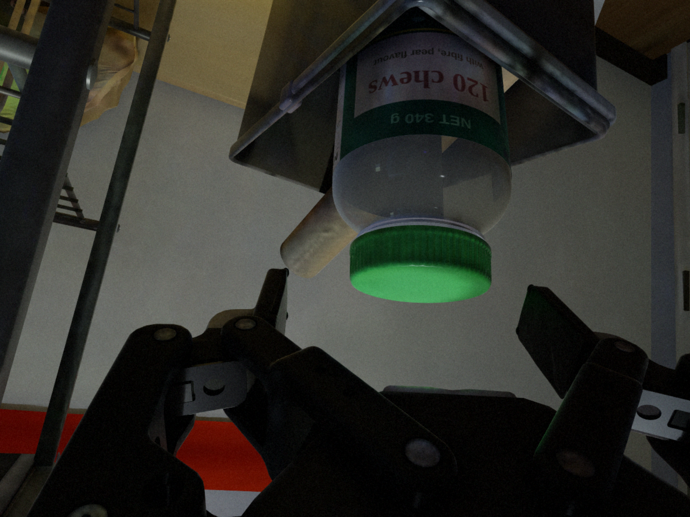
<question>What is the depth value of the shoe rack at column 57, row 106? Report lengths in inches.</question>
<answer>About 5.0 inches</answer>
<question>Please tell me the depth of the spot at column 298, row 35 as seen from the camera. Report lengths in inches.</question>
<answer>About 10.9 inches</answer>
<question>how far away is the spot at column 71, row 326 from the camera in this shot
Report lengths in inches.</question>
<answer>About 14.2 inches</answer>
